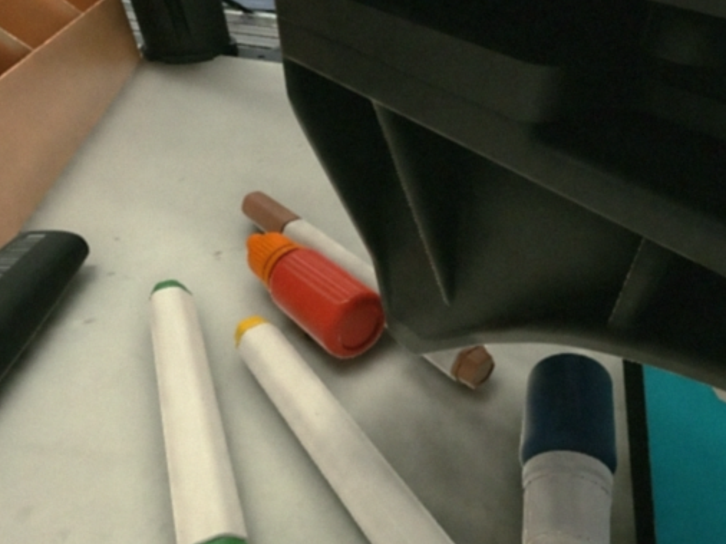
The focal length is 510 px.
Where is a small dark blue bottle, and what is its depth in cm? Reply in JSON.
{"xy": [558, 439], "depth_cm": 10.5}
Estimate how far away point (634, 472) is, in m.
0.120
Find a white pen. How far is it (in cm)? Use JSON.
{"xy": [194, 435], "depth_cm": 11.4}
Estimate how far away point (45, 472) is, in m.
0.122
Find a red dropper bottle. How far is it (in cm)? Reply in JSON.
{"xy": [330, 292], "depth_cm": 13.8}
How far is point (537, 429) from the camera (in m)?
0.109
